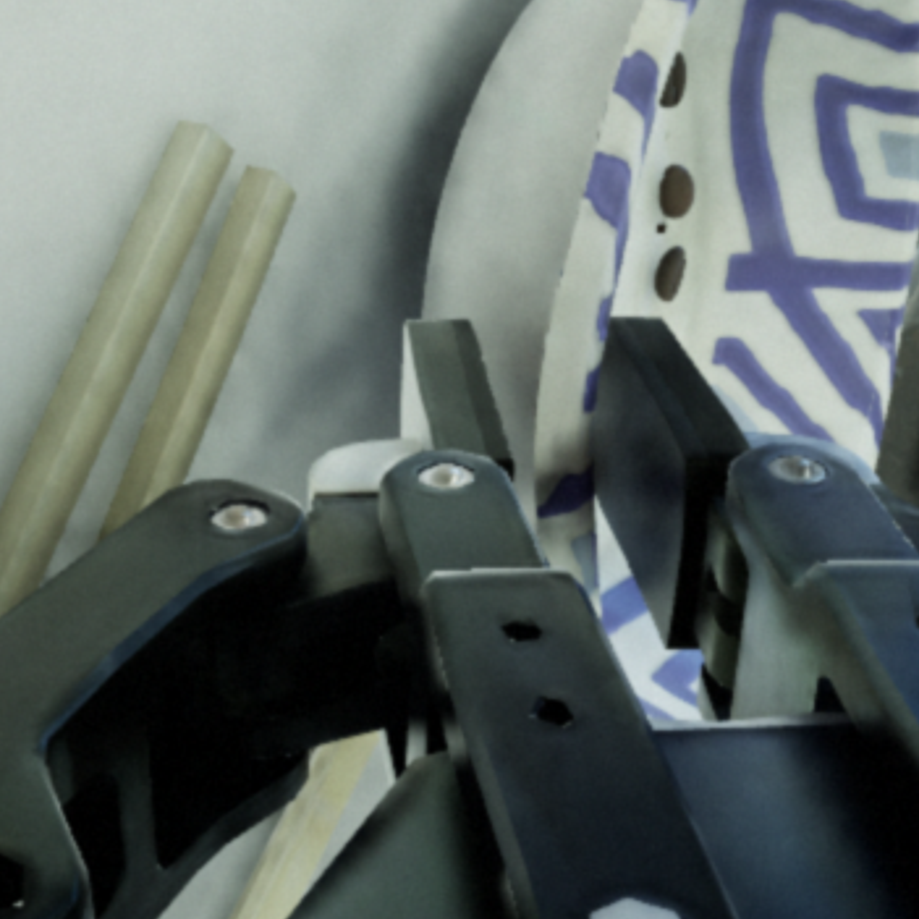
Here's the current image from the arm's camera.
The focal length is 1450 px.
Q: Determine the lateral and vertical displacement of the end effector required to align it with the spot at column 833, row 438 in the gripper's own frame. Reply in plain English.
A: 7.3cm right and 4.4cm down, roughly.
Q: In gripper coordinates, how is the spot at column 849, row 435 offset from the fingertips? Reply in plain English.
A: Move 7.6cm right, 4.4cm down and 7.7cm forward.
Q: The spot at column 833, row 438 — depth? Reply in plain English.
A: The spot at column 833, row 438 sits about 26.4cm away.
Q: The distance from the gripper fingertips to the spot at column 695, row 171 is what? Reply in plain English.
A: roughly 10.8cm
